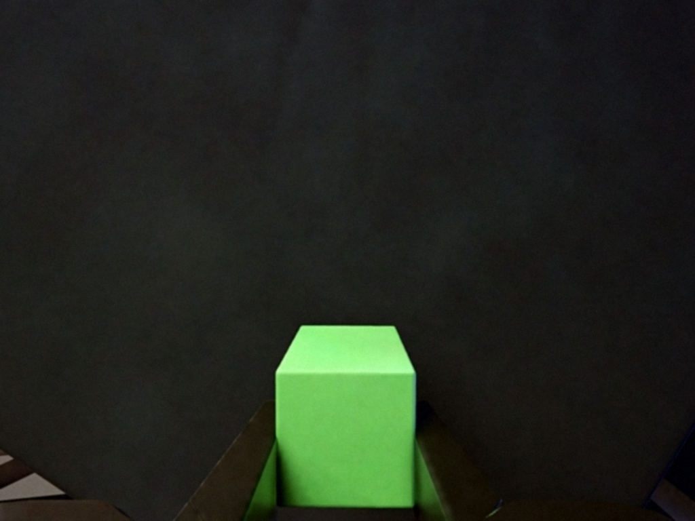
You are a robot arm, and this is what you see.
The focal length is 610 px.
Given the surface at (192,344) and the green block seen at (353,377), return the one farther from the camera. The surface at (192,344).
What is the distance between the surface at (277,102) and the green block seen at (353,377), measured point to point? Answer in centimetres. 12.7 centimetres.
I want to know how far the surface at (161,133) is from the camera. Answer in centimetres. 22.0 centimetres.
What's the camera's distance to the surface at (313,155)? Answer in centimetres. 21.7 centimetres.
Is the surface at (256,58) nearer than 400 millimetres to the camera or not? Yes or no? Yes.
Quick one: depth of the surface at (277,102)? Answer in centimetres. 21.7 centimetres.
